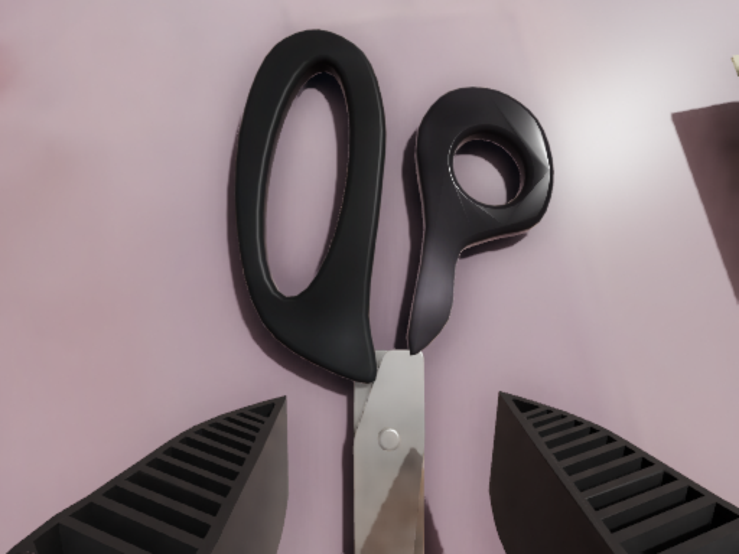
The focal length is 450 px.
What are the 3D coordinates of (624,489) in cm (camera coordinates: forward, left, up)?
(6.3, -3.6, -3.0)

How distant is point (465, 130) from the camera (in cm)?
12.5

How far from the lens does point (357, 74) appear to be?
128 millimetres

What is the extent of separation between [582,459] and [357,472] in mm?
59

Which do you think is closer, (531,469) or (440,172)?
(531,469)

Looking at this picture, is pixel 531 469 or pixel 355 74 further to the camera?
pixel 355 74

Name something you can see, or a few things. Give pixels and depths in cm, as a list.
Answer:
- black handled scissors (388,507): 10.9 cm

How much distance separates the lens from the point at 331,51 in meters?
0.13

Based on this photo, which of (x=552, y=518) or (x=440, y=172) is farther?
(x=440, y=172)

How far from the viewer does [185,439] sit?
0.245ft

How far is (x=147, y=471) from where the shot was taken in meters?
0.07

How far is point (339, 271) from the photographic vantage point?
11.7 cm

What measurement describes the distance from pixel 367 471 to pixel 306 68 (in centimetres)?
11.1

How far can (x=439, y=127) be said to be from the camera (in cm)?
12.5

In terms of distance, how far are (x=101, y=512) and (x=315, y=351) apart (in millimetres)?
60

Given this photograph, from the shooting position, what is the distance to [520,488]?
0.08 m

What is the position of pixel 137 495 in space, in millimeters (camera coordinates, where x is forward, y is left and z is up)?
(61, 32, -30)

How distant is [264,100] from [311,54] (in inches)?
0.77
